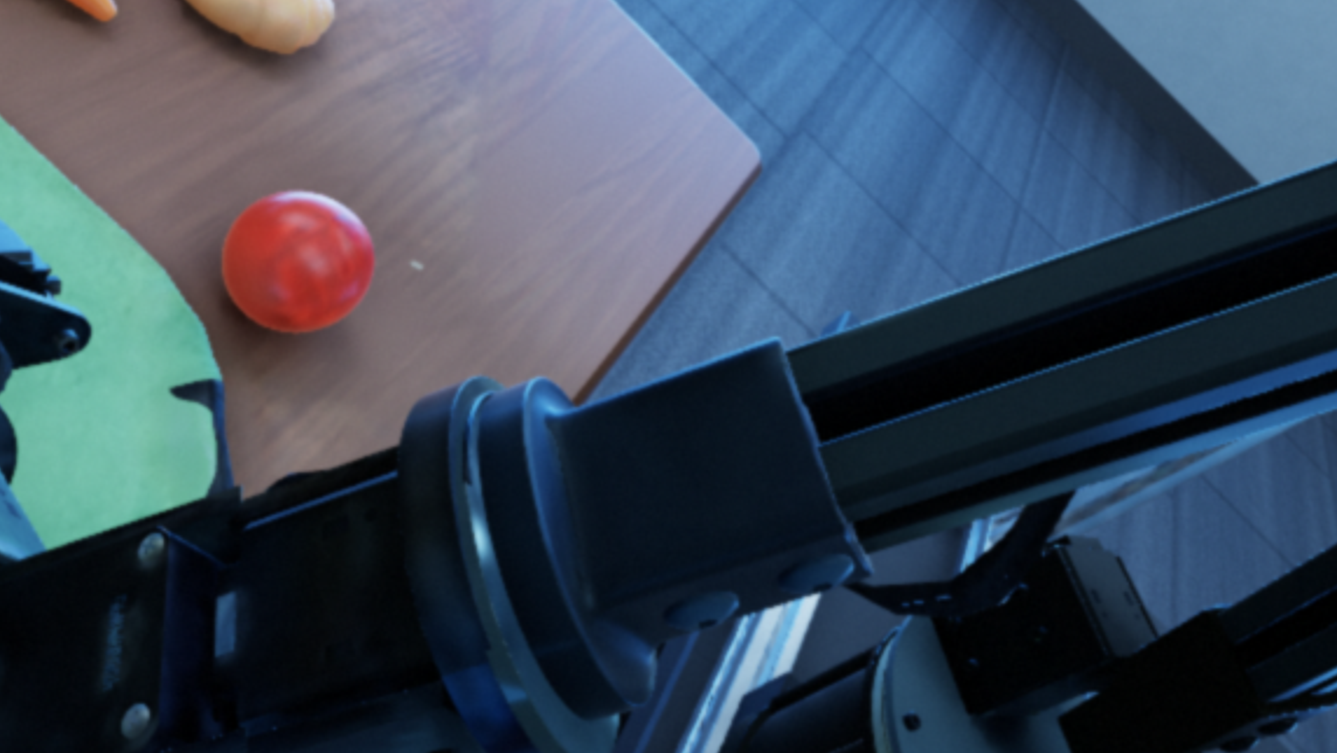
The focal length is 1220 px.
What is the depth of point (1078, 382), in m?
0.130
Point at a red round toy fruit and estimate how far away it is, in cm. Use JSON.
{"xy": [302, 239], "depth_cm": 36.6}
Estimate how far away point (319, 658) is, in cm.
14.3
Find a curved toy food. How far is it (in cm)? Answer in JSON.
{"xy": [253, 15], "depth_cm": 45.3}
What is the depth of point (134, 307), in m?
0.364
